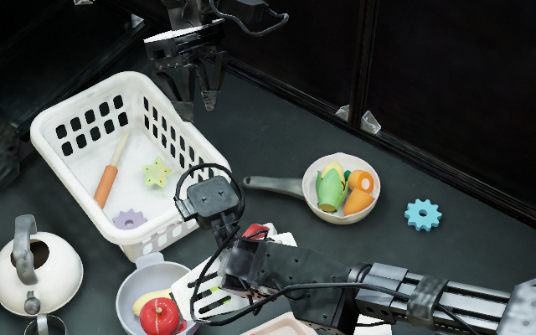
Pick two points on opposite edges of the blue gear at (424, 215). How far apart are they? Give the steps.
Actual size ≈ 5.4 cm
Opposite edges: (404, 215), (441, 215)
Apparent size = 441 - 404 = 37 px
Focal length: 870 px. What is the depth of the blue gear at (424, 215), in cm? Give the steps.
Depth = focal length · actual size / apparent size = 870 · 5.4 / 37 = 127.0 cm
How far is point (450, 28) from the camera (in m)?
1.166
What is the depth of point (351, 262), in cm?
126.0
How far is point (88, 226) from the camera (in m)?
1.301
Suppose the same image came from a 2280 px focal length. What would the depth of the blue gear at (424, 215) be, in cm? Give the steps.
Depth = focal length · actual size / apparent size = 2280 · 5.4 / 37 = 332.8 cm
